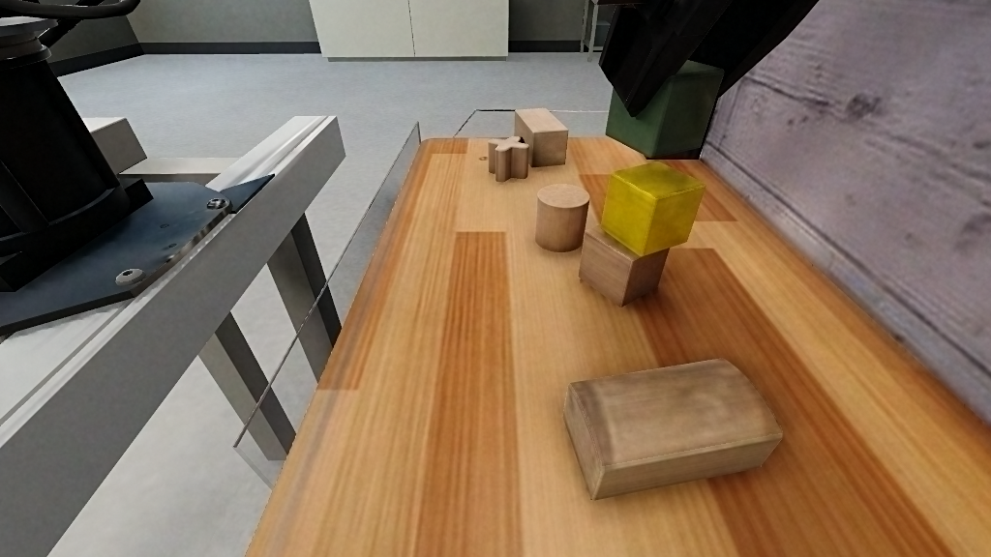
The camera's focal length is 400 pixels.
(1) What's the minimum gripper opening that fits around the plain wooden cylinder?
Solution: Approx. 27 millimeters
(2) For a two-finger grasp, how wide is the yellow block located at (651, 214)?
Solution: Approx. 39 millimeters
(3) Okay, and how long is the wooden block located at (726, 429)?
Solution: Approx. 60 millimeters
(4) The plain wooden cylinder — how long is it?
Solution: Approx. 39 millimeters
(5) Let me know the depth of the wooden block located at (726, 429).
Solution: Approx. 118 millimeters
